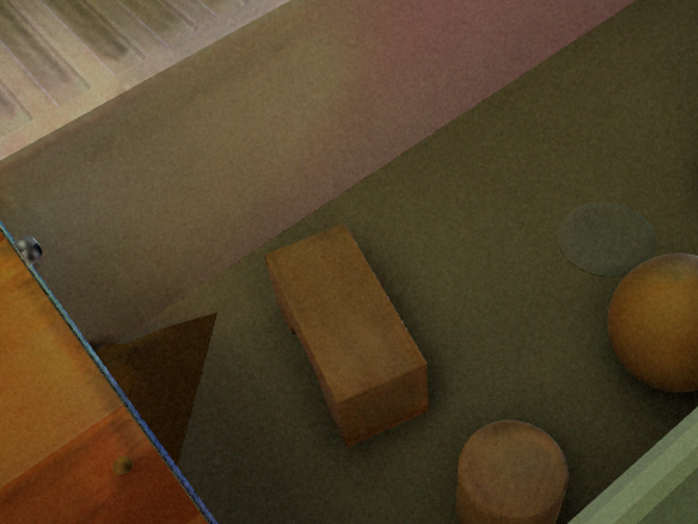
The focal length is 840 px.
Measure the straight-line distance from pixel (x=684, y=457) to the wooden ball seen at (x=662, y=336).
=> ~3.4 in
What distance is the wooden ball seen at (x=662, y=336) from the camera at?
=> ~9.4 in
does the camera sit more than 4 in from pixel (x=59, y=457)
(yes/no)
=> Yes
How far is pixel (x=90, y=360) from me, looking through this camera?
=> ~7.1 in
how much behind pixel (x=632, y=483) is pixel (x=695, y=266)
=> ~3.5 in
